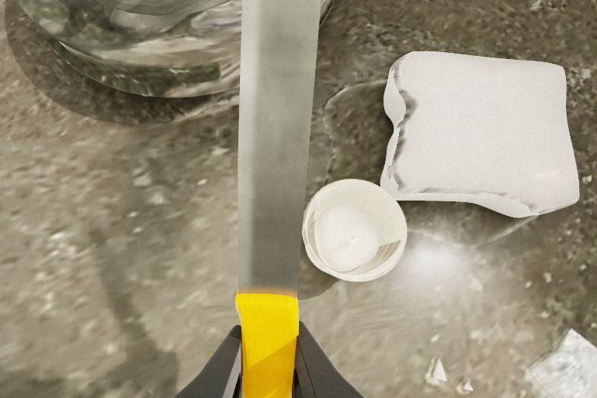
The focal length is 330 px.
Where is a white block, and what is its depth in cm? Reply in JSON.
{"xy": [446, 129], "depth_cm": 22.1}
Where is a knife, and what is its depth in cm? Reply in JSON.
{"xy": [267, 111], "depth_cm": 7.1}
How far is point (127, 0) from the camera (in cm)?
20.0
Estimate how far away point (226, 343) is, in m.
0.094
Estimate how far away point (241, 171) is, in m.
0.078
